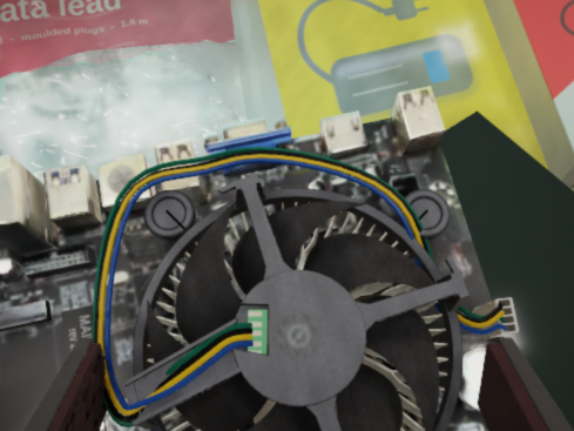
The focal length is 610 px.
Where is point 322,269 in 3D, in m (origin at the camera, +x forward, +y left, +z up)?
(0.169, -0.010, -0.015)

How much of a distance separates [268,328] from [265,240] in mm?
22

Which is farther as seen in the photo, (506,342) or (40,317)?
(40,317)

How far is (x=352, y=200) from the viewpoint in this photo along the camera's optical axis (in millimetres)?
179

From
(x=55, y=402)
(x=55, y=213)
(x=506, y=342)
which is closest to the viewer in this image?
(x=55, y=402)

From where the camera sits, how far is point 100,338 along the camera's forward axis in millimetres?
161

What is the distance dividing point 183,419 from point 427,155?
0.123 m

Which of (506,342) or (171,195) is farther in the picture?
(171,195)

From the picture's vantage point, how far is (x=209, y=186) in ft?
0.711

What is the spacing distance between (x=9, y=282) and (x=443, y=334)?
14.3 cm

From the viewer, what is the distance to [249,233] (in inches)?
6.89

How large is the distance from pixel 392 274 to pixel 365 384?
30mm

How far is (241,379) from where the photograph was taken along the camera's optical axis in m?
0.157

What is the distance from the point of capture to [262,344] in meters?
0.150

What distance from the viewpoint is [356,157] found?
0.722 ft

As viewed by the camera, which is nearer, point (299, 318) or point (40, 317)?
point (299, 318)

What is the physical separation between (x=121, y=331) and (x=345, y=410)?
86 millimetres

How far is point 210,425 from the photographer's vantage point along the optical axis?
160 millimetres

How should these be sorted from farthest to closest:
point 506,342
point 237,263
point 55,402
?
point 237,263, point 506,342, point 55,402

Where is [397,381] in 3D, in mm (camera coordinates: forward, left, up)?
(170, -31, -46)

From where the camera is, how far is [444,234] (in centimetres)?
21.2

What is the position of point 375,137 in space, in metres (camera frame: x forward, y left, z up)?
(0.222, -0.032, 0.028)
